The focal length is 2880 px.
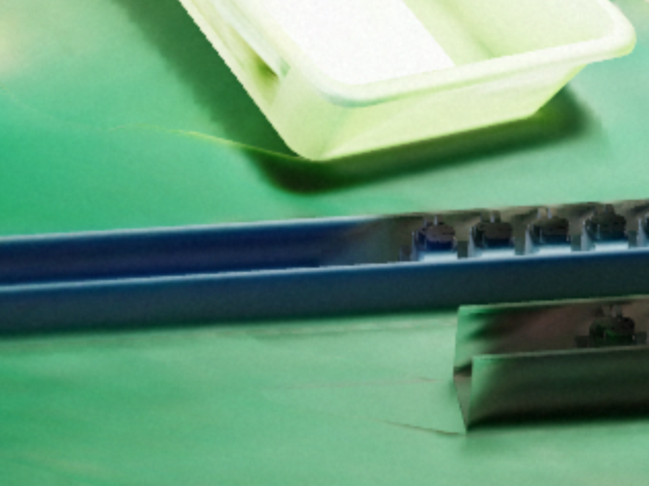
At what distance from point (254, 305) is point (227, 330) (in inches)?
1.13

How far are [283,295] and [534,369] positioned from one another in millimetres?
200

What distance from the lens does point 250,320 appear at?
2056 millimetres

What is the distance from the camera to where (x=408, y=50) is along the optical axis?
2332 millimetres

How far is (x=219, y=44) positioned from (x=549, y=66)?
29.8 cm

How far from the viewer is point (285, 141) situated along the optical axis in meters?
2.237

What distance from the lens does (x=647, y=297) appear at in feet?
6.566

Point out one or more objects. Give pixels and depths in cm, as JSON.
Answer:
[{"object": "long blue rail", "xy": [29, 295], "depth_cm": 201.3}, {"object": "green plastic basket", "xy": [544, 17], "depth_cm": 228.3}]

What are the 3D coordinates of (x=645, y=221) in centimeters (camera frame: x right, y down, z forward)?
(23.3, -1.6, 209.0)

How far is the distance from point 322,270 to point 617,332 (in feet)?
0.708

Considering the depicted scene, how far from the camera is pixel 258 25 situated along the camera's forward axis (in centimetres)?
219.4

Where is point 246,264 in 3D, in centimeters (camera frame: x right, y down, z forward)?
(-5.7, 1.6, 210.2)

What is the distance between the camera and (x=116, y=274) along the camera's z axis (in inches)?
82.31

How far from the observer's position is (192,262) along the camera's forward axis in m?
2.093

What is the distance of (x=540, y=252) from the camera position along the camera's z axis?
2075 millimetres
